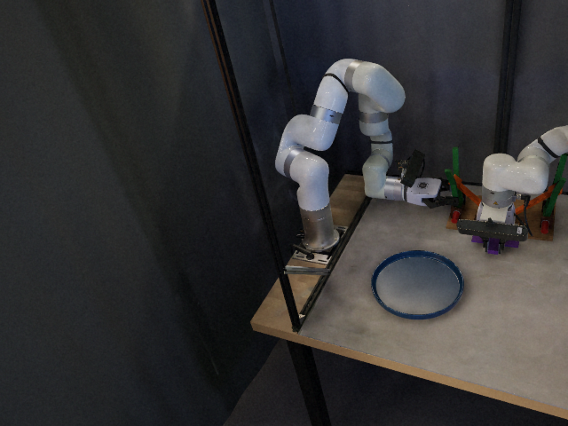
1. Between the blue round tray seen at <414, 280> and pixel <335, 372>, what's closest to the camera?
the blue round tray seen at <414, 280>
2. depth of pixel <472, 197>
Report lengths in feet.
5.2 feet
3. Has pixel <83, 231> got more than 2.2 feet of space between it and the camera? Answer yes or no.
yes
4. What's the z-distance of pixel <321, 140> from the camera (feet)?
4.7 feet
5. How much distance separates the camera from pixel <563, 19> (feet)?
4.9 feet
6. How far away does pixel <397, 70> sit from the point where this was shot (feet)?
6.0 feet
7. What depth would a depth sensor at the camera report for pixel <414, 385> (feet)?
6.8 feet
